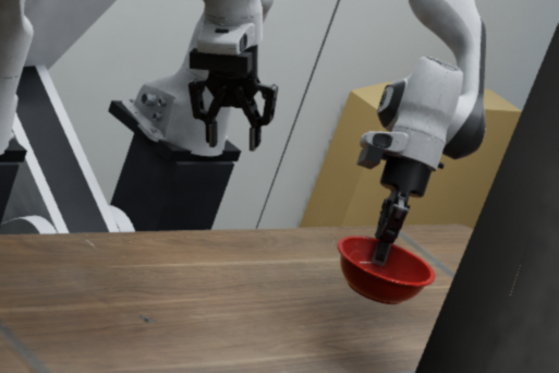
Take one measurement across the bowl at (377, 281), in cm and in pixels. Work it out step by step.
Real size ≈ 14.2 cm
Opposite edges: (340, 254), (423, 288)
Apparent size = √((423 - 340)² + (288 - 254)²) = 90 px
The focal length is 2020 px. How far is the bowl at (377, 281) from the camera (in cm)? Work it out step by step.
Depth = focal length · real size / apparent size = 2020 · 14.2 / 90 = 318.7 cm
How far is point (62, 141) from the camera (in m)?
3.717
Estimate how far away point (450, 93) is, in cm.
326.2
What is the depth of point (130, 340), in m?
2.998
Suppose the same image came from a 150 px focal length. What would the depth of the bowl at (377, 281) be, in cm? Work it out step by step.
Depth = focal length · real size / apparent size = 150 · 14.2 / 90 = 23.7 cm
